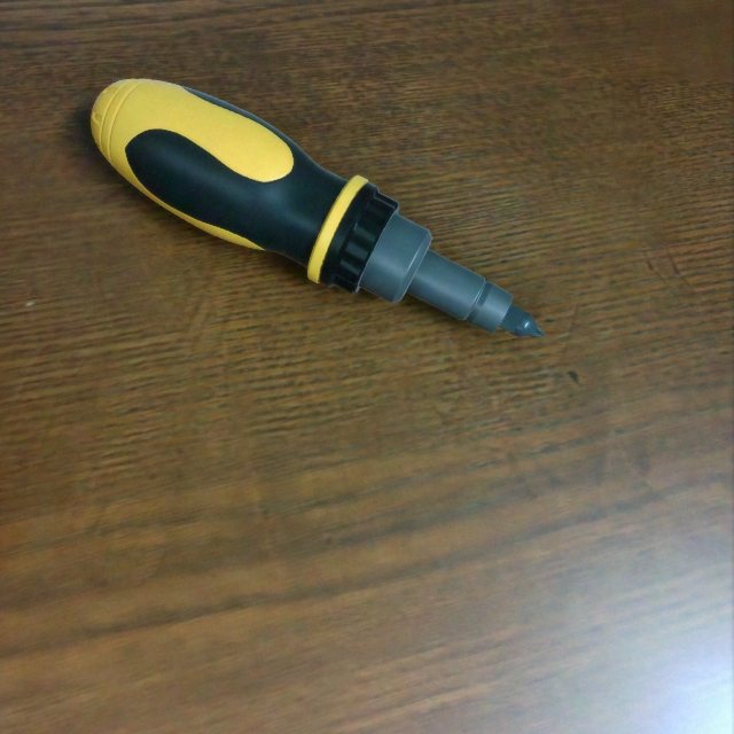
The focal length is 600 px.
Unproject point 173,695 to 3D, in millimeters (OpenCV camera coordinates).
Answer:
(-40, 68, 124)

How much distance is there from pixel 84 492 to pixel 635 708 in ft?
0.435

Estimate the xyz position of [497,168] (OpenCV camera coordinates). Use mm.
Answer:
(39, -60, 179)

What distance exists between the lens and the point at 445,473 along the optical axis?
14.6cm

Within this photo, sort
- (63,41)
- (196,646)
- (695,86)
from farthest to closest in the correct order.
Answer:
(695,86), (63,41), (196,646)

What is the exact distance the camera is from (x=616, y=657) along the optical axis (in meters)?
0.136

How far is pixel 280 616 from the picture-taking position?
5.16 inches

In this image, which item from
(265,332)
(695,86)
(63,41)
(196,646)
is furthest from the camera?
(695,86)

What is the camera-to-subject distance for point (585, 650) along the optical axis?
136 mm

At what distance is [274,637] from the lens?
0.425 ft

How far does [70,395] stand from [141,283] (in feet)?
0.108

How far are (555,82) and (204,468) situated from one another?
16.2 centimetres

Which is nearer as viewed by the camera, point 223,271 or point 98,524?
point 98,524

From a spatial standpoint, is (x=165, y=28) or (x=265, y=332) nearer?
(x=265, y=332)

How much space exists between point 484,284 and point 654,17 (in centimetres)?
14.2

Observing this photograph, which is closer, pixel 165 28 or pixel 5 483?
pixel 5 483

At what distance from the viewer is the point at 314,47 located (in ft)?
0.613

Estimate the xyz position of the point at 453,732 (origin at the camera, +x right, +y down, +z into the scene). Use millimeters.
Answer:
(18, 78, 127)

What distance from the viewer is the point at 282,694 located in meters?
0.126

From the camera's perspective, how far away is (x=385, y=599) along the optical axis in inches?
5.30

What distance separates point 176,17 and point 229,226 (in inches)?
3.55

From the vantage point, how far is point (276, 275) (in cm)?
15.9

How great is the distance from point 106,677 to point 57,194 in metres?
0.119
